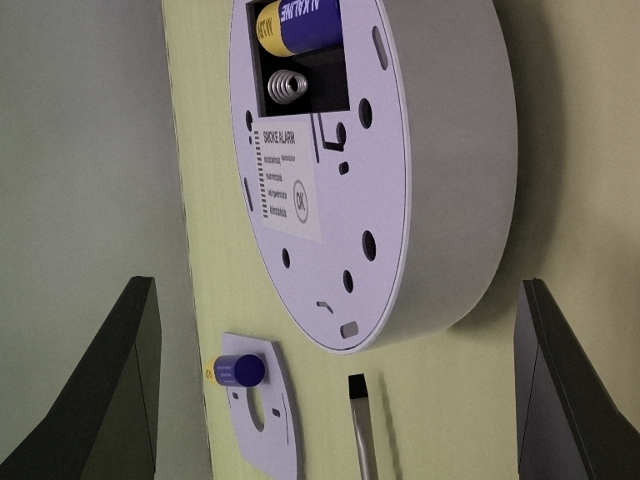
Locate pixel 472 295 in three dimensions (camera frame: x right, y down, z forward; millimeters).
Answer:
(32, 11, 179)

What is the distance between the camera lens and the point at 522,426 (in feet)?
0.396

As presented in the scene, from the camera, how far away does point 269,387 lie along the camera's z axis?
0.361m

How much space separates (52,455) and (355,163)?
3.74 inches

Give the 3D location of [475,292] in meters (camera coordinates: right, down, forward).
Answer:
(0.032, 0.011, 0.178)

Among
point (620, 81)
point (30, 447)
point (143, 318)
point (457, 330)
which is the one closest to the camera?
point (30, 447)

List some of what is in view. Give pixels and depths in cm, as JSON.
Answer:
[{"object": "white mounting plate", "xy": [266, 452], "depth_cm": 38.1}]

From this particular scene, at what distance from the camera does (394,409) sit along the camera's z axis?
0.856ft

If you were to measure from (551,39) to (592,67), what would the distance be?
1.3cm

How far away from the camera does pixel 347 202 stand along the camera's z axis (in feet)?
0.594

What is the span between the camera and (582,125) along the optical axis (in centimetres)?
16.4

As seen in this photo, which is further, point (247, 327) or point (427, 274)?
point (247, 327)

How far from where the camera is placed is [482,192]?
0.162 metres

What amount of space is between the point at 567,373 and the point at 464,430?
0.123 metres

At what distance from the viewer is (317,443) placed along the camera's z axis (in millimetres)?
329

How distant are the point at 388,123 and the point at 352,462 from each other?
6.72 inches

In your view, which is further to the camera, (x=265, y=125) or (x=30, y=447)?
(x=265, y=125)

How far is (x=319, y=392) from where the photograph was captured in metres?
0.319
